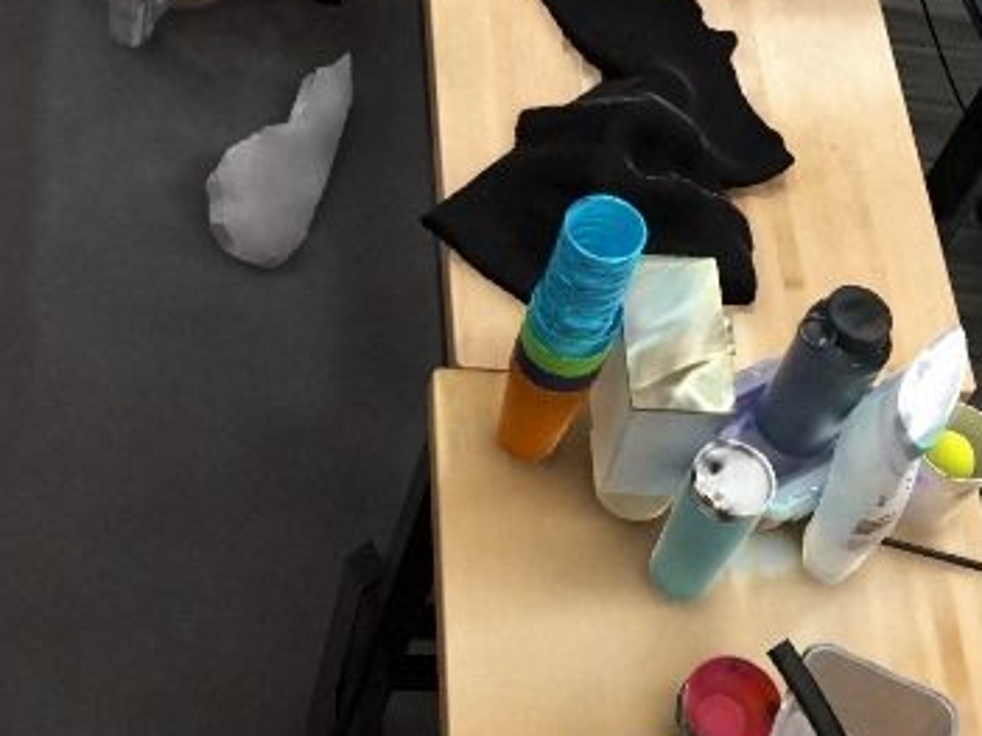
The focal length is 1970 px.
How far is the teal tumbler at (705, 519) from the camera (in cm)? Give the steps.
Real size ≈ 7.5 cm
Edge pixels: (674, 504), (745, 539)
Size in pixels = √((745 − 674)² + (539 − 504)²) = 79 px
Distance = focal length × real size / size in pixels = 1970 × 7.5 / 79 = 187.0 cm
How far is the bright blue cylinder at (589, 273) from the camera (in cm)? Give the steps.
Real size ≈ 14.1 cm
Edge pixels: (566, 338), (616, 199)
Size in pixels = √((616 − 566)² + (338 − 199)²) = 148 px
Distance = focal length × real size / size in pixels = 1970 × 14.1 / 148 = 187.7 cm
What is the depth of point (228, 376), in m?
3.171
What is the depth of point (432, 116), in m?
2.293
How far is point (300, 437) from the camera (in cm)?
313.8
